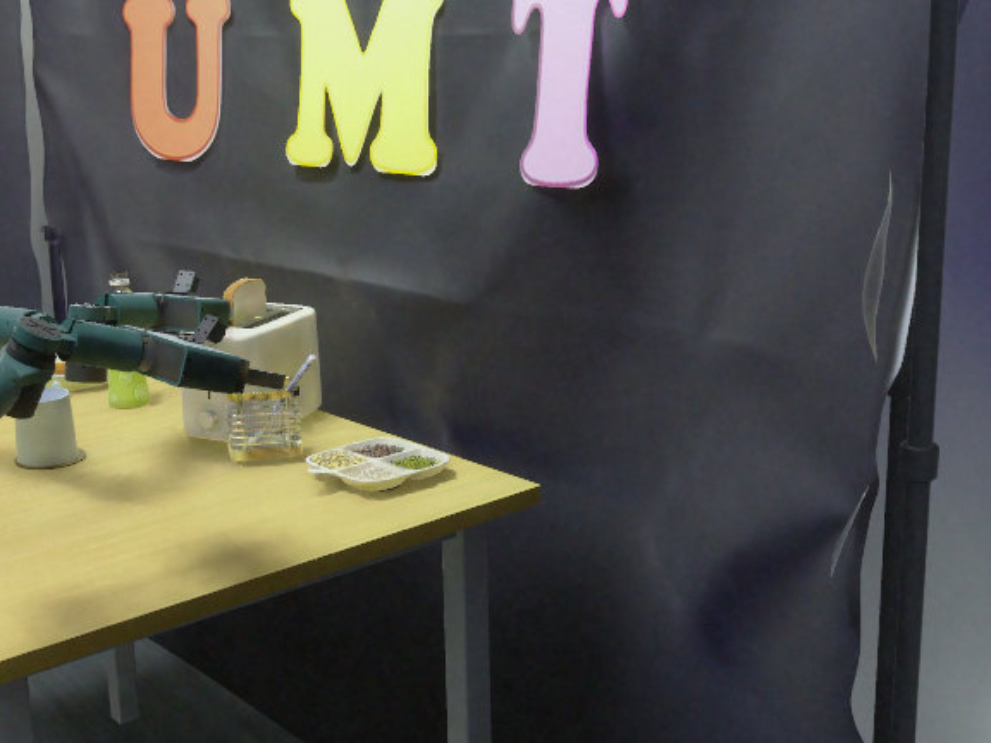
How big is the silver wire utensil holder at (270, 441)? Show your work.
True span ~ 9.5 cm
Edges: (261, 392), (267, 458)
Span in pixels = sqrt((267 - 261)**2 + (458 - 392)**2) = 66 px
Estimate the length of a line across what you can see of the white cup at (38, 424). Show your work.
True span ~ 8.0 cm
Edges: (15, 428), (73, 420)
Span in pixels = sqrt((73 - 15)**2 + (428 - 420)**2) = 59 px
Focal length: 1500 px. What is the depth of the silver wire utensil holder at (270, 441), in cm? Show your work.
Depth = focal length * true span / span in pixels = 1500 * 9.5 / 66 = 215.9 cm
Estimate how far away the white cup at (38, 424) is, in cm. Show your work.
Depth = focal length * true span / span in pixels = 1500 * 8.0 / 59 = 203.4 cm
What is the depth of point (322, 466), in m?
1.962
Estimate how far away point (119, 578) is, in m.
1.682
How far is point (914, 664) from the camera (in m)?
1.480
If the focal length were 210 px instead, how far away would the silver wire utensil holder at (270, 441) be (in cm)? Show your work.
Depth = focal length * true span / span in pixels = 210 * 9.5 / 66 = 30.2 cm
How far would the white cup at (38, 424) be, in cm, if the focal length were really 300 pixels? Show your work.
Depth = focal length * true span / span in pixels = 300 * 8.0 / 59 = 40.7 cm
